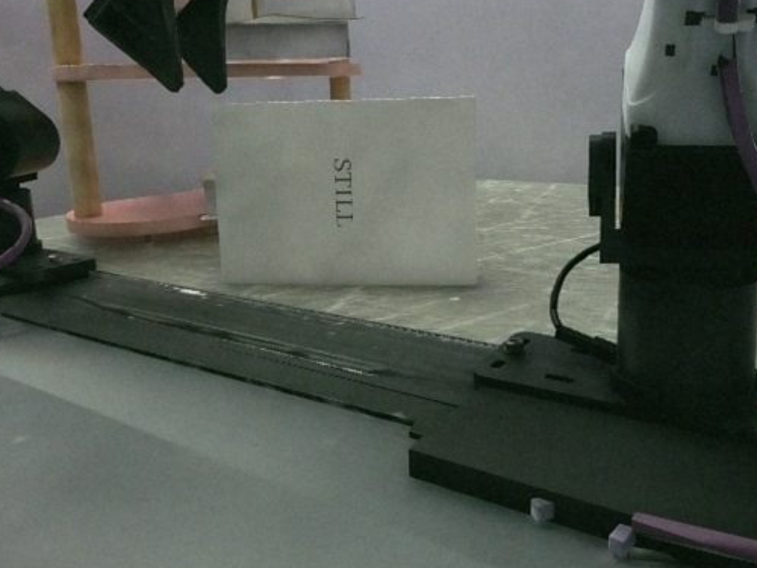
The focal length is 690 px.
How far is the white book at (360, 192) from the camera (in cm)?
58.9
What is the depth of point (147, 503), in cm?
28.7
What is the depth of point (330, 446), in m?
0.33
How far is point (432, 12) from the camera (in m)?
1.22
